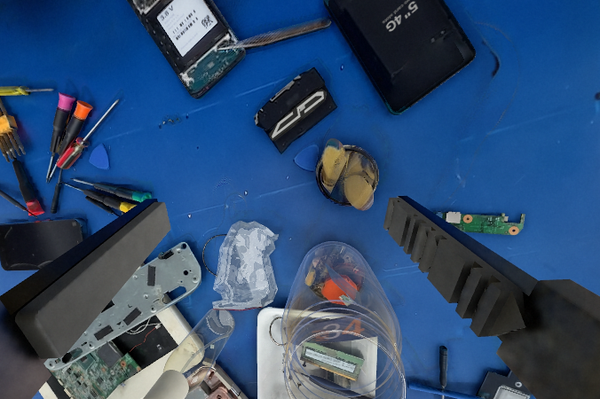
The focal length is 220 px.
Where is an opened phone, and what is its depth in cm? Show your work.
Position in the image: (185, 17)
Opposite edges: (156, 44), (215, 4)
Size in pixels = sqrt((215 - 156)**2 + (44 - 4)**2) = 71 px
Physical size ~ 8.0 cm
Distance = focal length * physical size / size in pixels = 220 * 8.0 / 71 = 24.8 cm
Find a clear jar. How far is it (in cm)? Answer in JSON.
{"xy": [334, 371], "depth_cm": 16.2}
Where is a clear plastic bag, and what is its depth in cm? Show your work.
Position in the image: (243, 254)
Opposite edges: (244, 310), (246, 222)
Size in pixels = sqrt((246 - 244)**2 + (310 - 222)**2) = 88 px
Physical size ~ 11.0 cm
Distance = focal length * physical size / size in pixels = 220 * 11.0 / 88 = 27.5 cm
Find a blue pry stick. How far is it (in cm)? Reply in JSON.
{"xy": [456, 395], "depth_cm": 23.0}
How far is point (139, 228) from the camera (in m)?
0.060
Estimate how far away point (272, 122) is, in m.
0.238
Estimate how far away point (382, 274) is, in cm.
24.2
